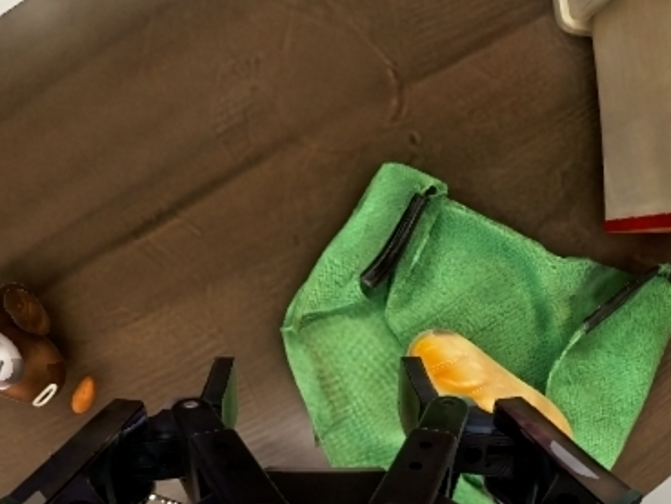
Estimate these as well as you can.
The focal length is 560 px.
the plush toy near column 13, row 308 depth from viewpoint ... 22.5 centimetres
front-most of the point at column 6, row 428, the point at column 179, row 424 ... the point at column 179, row 424
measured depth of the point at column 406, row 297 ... 27.5 centimetres
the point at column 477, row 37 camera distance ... 28.6 centimetres
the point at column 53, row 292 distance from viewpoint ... 27.4 centimetres
